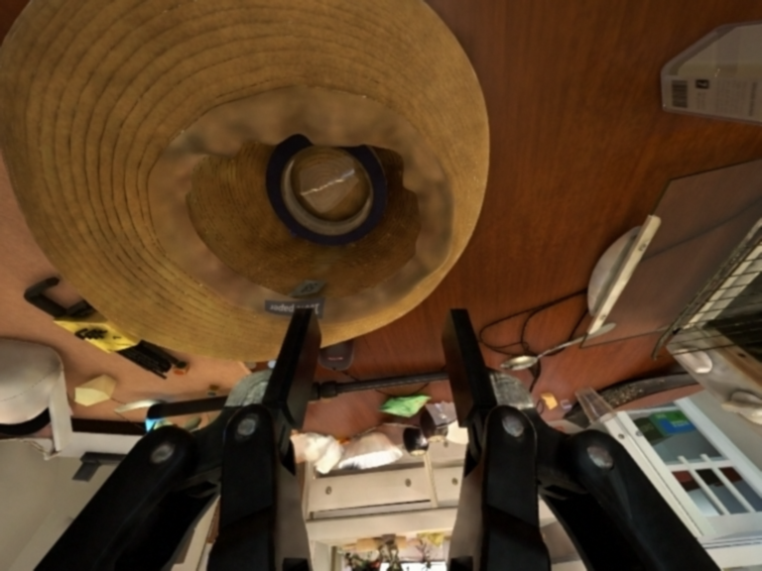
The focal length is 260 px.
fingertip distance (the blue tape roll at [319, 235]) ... 17.4 cm
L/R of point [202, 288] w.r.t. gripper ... left
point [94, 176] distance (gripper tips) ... 17.4 cm
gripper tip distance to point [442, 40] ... 16.8 cm
